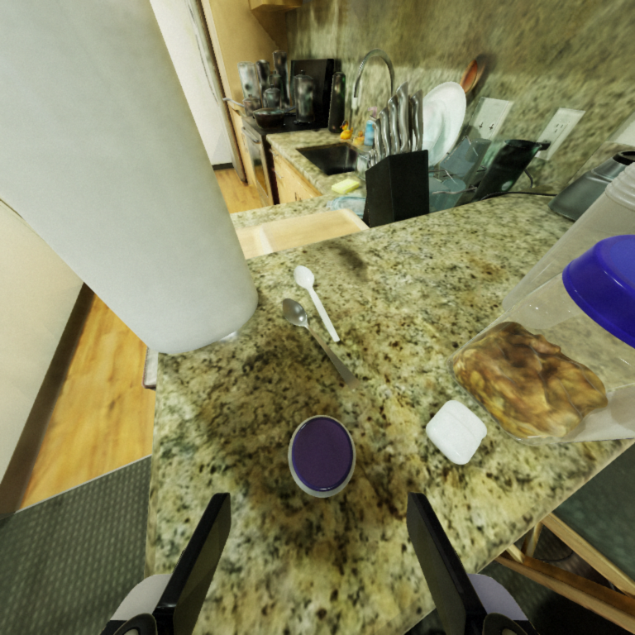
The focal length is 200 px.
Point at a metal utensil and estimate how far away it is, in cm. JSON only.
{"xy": [295, 313], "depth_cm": 31.8}
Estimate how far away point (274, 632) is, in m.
0.146
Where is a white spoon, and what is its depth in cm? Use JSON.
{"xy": [307, 280], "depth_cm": 36.7}
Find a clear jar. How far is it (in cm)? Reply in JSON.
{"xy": [549, 365], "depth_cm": 15.6}
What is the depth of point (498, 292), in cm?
34.9
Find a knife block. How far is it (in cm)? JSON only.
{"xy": [394, 191], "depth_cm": 51.2}
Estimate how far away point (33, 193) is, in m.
0.128
